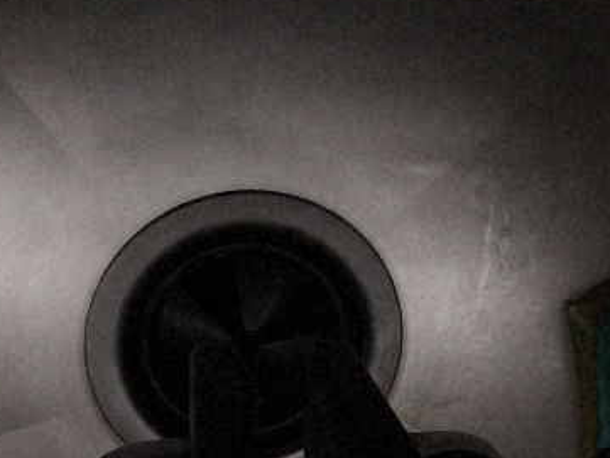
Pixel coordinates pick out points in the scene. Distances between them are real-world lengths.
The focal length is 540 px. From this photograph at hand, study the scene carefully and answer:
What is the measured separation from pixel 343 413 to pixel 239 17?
133 mm

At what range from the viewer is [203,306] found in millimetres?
188

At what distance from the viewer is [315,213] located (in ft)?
0.583

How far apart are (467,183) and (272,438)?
12.1cm

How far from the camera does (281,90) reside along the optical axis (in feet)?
0.552

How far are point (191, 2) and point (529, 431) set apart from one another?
213mm

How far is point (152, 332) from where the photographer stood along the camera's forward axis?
18.4cm

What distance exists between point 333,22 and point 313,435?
13.2cm

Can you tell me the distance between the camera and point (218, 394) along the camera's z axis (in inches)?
2.58

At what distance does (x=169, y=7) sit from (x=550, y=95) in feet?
0.461

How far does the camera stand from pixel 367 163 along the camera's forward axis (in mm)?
179

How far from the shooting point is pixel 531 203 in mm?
193

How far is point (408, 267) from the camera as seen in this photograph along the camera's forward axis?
18.8 centimetres

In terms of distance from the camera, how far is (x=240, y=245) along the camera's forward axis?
0.184m

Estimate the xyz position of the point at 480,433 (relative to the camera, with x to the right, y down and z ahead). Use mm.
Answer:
(76, 82, 206)

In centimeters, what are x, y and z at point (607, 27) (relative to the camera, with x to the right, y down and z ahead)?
(12.8, -8.2, 19.0)

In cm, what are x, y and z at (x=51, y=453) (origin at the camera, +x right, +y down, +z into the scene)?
(-9.1, 8.4, 17.0)
